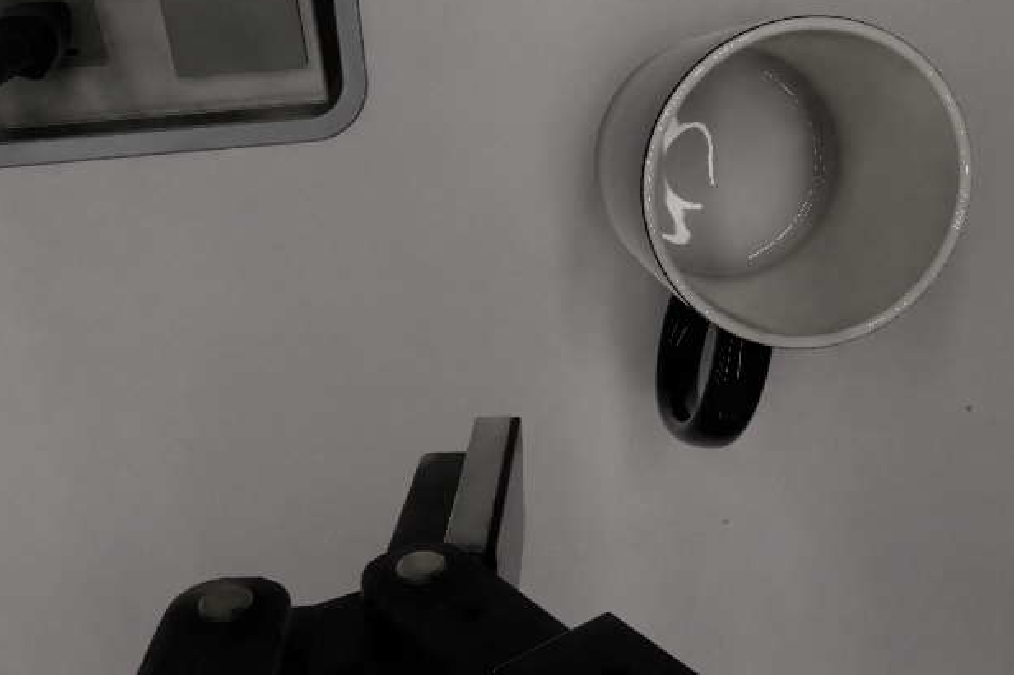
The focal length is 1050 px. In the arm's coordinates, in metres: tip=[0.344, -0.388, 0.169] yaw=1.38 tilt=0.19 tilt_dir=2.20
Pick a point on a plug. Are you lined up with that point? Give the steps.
Plug: pixel (41, 27)
Where the gripper would land: (614, 253)
Gap right in the picture ≈ -0.185 m
Gap up in the picture ≈ 0.072 m
Picture right, in the arm's axes = (cos(yaw), sin(yaw)) = (cos(1.38), sin(1.38)) = (0.190, 0.982)
Picture up, in the arm's axes = (-sin(yaw), cos(yaw)) = (-0.982, 0.190)
Move = gap right · picture right + gap up · picture up = -0.185 · (0.190, 0.982) + 0.072 · (-0.982, 0.190) = (-0.106, -0.168) m
Target = tip + move = (0.344, -0.388) + (-0.106, -0.168) = (0.238, -0.556) m
Distance to move = √((-0.106)² + (-0.168)²) = 0.199 m
Lined up (within 0.02 m)? 0.199 ≥ 0.02, so no
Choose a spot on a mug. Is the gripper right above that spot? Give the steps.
Mug: pixel (825, 186)
Where the gripper would land: (614, 253)
Gap right in the picture ≈ 0.069 m
Gap up in the picture ≈ 0.023 m
Picture right, in the arm's axes = (cos(yaw), sin(yaw)) = (cos(1.38), sin(1.38)) = (0.190, 0.982)
Picture up, in the arm's axes = (-sin(yaw), cos(yaw)) = (-0.982, 0.190)
Move = gap right · picture right + gap up · picture up = 0.069 · (0.190, 0.982) + 0.023 · (-0.982, 0.190) = (-0.009, 0.072) m
Target = tip + move = (0.344, -0.388) + (-0.009, 0.072) = (0.335, -0.316) m
Distance to move = √((-0.009)² + 0.072²) = 0.073 m
Lined up (within 0.02 m)? 0.073 ≥ 0.02, so no
